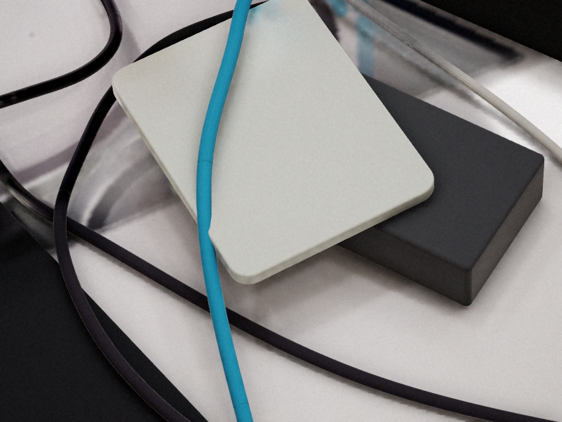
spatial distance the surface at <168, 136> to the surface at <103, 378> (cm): 7.4
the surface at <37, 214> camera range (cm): 72.3
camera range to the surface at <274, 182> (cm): 69.5
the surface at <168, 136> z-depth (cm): 70.7
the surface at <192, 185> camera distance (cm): 69.6
